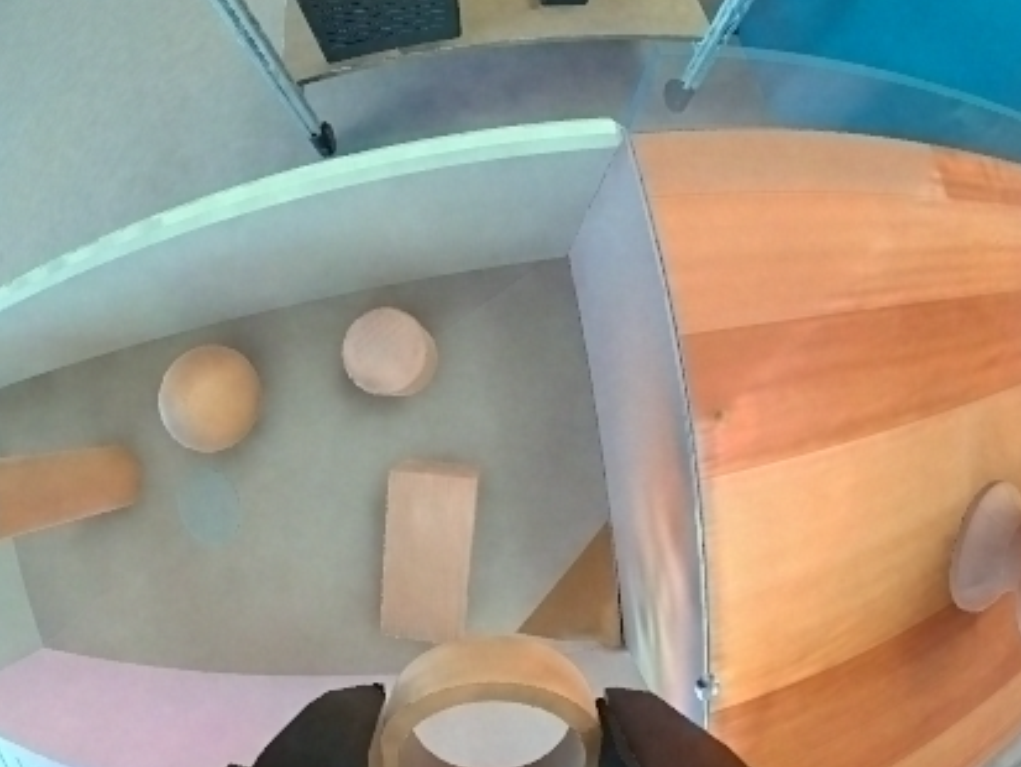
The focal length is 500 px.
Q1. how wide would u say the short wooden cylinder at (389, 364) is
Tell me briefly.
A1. I'd say 3.2 centimetres.

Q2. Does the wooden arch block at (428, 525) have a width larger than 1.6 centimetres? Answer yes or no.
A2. yes

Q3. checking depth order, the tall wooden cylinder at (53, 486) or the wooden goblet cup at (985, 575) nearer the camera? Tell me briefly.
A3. It's the wooden goblet cup.

